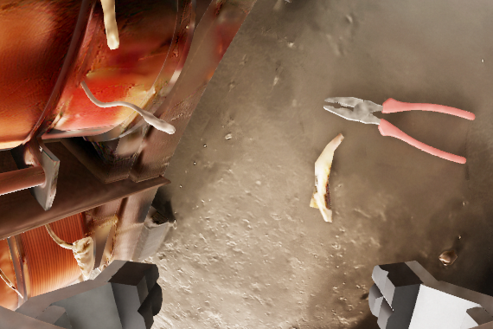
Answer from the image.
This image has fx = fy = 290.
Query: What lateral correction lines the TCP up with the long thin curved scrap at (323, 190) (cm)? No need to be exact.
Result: 8cm right to line up with the long thin curved scrap at (323, 190).
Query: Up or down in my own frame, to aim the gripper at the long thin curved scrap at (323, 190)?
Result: In the gripper's own frame, pointing straight at the long thin curved scrap at (323, 190) requires the gripper to move down.
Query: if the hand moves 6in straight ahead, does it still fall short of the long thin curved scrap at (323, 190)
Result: yes
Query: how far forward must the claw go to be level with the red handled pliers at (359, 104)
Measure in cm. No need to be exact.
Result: Around 29cm forward.
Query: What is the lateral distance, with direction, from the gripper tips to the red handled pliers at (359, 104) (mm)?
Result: From here, 123mm right.
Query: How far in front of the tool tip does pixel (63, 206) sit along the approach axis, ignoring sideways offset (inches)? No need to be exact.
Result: Pixel (63, 206): 5in.
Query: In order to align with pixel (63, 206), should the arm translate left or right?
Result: Should be left.
